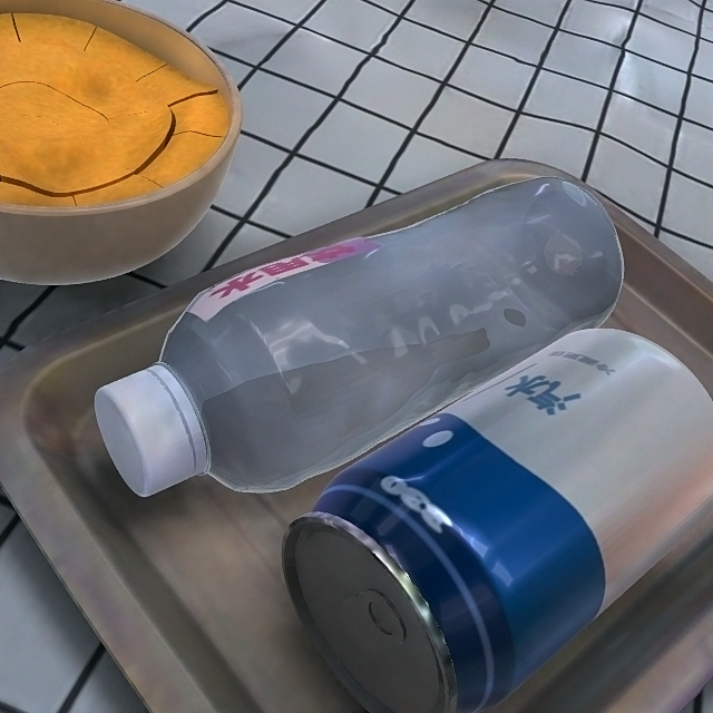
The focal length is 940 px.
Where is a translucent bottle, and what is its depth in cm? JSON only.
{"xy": [452, 324], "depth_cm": 25.8}
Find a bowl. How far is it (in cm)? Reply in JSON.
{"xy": [97, 234], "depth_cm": 25.7}
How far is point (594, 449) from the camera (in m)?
0.215
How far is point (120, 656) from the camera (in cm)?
21.3
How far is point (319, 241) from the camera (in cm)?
32.1
